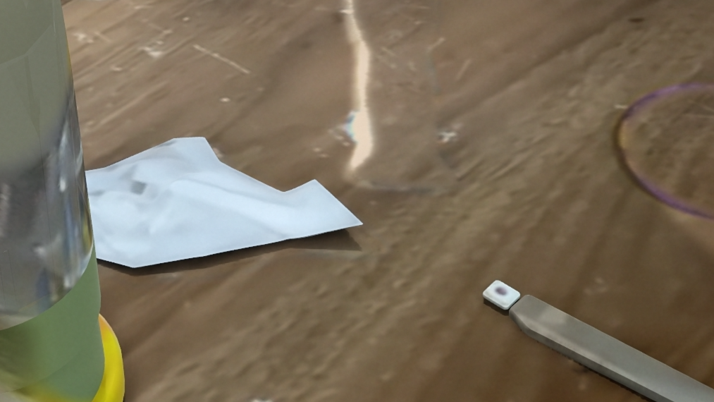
Work out how far the long grey metal bar @ (656,379) is from the camera's viewpoint. Reply in plain English. -> The camera is 36.1 centimetres from the long grey metal bar @ (656,379).
Depth reading at the white crumpled tissue @ (205,206)? Reply in plain English. -> Somewhere near 39.1 centimetres.
is the camera less than 20 centimetres away from the spot at pixel (285,233)
(yes/no) -> No
I'm trying to figure out if the spot at pixel (512,384) or the spot at pixel (518,88) is closer to the camera. Which? Reply in plain English. -> The spot at pixel (512,384) is in front.
camera to the spot at pixel (705,352) distance pls
Reply in plain English. -> Maybe 37.2 centimetres.
So how far away from us is the spot at pixel (662,266) in this picture? Reply in plain English. -> Its depth is about 39.3 centimetres.
I want to know how far the spot at pixel (520,228) is from the camera. Reply in plain English. -> It's roughly 40.0 centimetres from the lens.
